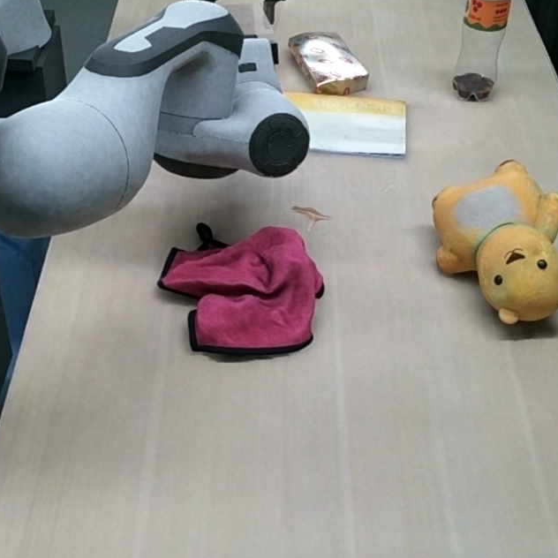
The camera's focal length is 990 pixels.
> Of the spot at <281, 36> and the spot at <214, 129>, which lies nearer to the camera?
spot at <214, 129>
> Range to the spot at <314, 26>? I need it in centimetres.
163.6
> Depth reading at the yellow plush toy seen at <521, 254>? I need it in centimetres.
104.9
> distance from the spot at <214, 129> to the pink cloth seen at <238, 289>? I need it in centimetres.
17.5
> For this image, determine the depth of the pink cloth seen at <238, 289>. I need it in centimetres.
108.0
